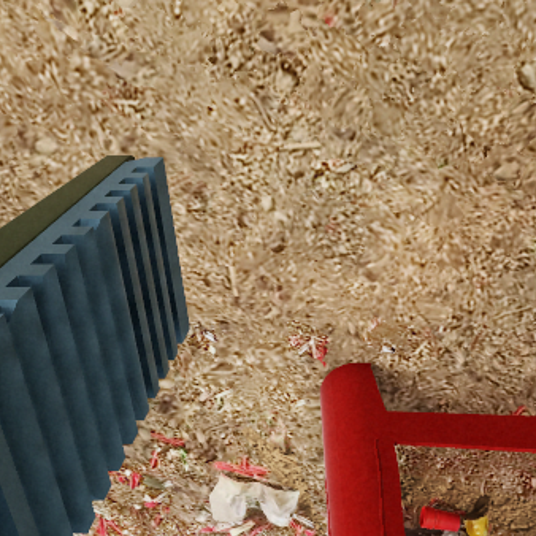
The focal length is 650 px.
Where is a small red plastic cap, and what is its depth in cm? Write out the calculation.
Location: (447, 522)
Endpoints: (420, 516), (459, 523)
Size in the image = √((459 - 420)² + (523 - 516)²) = 40 px
Actual size ≈ 3.4 cm
Distance from the camera = focal length × actual size / size in the image = 650 × 3.4 / 40 = 55.2 cm
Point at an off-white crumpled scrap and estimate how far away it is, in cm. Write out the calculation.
Location: (245, 497)
Endpoints: (211, 494), (293, 513)
Size in the image = √((293 - 211)² + (513 - 494)²) = 84 px
Actual size ≈ 7.1 cm
Distance from the camera = focal length × actual size / size in the image = 650 × 7.1 / 84 = 54.9 cm
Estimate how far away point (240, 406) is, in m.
0.510
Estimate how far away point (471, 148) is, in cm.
40.6
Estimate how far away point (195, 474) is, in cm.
54.7
